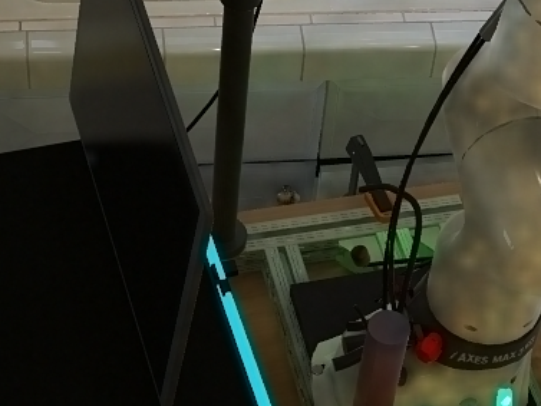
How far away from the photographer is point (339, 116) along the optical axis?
1953 millimetres

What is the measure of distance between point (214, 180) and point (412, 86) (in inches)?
15.25

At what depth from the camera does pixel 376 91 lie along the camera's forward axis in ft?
6.314

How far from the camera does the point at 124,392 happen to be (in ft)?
4.425

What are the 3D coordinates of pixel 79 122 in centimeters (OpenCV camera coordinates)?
(-17.9, -7.6, 151.4)

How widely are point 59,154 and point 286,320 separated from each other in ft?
1.013

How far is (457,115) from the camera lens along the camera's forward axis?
1.358 metres

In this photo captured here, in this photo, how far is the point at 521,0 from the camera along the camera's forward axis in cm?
119.3

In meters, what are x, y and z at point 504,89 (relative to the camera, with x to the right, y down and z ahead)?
(0.186, -0.090, 1.261)

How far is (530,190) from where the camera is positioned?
1270mm

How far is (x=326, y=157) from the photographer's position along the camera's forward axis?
201.2 centimetres

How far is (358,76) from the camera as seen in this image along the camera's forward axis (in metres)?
1.884
